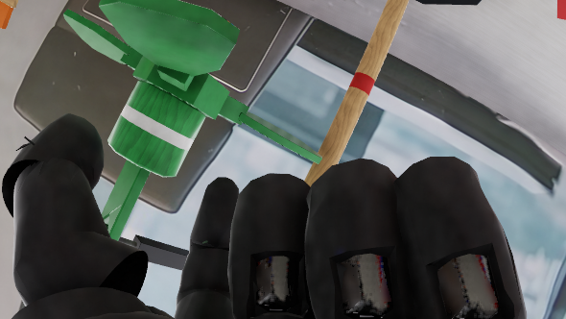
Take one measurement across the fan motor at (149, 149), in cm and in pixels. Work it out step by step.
Real span ~ 3.8 cm
Opposite edges: (112, 130), (180, 166)
Span in the image = sqrt((180 - 112)**2 + (166 - 130)**2) = 77 px
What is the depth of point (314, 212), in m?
0.065
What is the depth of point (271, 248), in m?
0.063
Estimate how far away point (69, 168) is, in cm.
7.2
